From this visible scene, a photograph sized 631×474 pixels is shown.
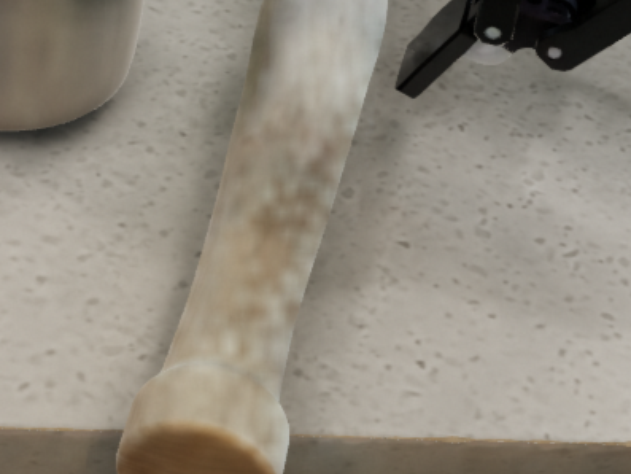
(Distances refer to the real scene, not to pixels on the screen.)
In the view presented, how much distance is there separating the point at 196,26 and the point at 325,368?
15.2 cm

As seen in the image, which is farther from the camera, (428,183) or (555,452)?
(428,183)

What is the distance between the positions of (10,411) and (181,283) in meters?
0.07

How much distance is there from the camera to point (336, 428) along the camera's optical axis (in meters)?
0.48

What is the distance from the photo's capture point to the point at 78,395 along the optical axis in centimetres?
48.1

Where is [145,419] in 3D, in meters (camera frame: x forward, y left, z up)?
(0.437, 0.041, -0.043)

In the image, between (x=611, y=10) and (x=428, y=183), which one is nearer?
(x=611, y=10)

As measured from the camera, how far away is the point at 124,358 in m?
0.49

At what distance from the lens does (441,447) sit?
0.49 meters

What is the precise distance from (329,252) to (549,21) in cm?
9.4

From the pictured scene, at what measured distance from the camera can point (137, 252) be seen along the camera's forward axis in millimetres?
522

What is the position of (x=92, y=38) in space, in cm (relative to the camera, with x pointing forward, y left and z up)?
(53.3, 6.5, 5.8)

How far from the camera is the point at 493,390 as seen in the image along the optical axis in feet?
1.64

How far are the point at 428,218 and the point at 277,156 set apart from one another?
6.4cm

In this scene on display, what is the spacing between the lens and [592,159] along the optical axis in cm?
57.5

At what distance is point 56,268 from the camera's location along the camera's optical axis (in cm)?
51.3
